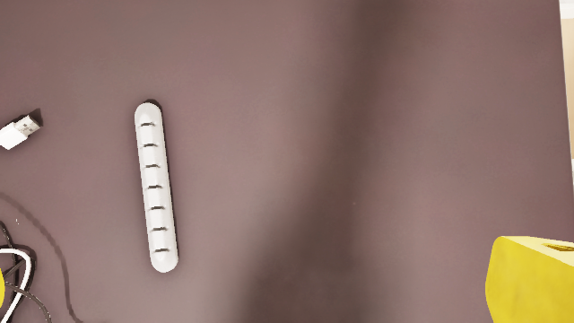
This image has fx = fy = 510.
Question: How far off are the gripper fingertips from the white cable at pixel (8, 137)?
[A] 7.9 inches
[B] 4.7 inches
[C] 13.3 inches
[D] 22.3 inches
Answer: [C]

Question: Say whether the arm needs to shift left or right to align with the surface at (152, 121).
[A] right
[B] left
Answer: [B]

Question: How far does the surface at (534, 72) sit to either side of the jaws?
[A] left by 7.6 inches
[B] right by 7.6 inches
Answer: [B]

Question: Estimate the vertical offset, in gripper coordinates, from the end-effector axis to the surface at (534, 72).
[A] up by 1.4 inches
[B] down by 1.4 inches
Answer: [B]

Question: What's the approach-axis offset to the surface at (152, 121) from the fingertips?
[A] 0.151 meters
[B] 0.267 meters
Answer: [B]

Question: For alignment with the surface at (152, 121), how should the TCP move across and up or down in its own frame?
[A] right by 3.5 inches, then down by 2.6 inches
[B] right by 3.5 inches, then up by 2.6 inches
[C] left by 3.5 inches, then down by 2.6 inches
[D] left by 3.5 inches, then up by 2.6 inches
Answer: [C]

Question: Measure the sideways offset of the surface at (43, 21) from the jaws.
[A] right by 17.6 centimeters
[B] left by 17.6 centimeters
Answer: [B]

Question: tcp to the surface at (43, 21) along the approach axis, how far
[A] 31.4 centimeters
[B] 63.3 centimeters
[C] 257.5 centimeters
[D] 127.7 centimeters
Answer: [A]

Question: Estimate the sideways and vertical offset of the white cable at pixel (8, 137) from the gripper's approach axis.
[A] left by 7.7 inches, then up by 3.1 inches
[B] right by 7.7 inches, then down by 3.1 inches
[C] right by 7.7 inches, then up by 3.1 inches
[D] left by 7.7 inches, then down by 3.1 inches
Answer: [D]

